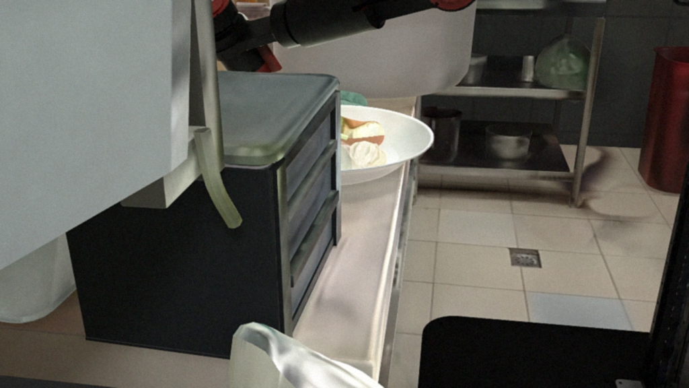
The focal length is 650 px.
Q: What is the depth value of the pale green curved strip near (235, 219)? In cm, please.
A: 39.6
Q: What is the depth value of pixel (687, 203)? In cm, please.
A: 106.8
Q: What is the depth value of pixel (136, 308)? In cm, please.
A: 49.1
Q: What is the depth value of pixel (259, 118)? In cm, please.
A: 48.2
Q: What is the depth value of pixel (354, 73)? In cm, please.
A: 111.6
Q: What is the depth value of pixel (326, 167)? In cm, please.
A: 60.8
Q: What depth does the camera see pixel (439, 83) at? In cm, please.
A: 116.0
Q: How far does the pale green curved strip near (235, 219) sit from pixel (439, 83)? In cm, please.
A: 82.8
